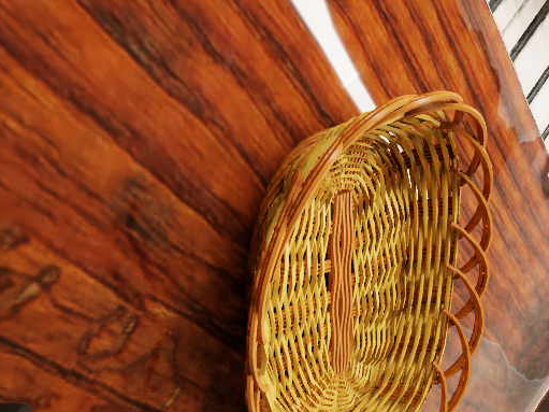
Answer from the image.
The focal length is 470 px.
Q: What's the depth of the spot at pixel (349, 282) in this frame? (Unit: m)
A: 0.244 meters
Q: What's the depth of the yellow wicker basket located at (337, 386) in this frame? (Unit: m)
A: 0.265 meters
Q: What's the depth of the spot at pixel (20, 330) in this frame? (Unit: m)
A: 0.163 meters
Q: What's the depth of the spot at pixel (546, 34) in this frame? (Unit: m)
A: 0.307 meters
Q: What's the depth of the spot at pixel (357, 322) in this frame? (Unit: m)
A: 0.257 meters
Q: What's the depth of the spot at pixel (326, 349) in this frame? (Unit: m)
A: 0.249 meters
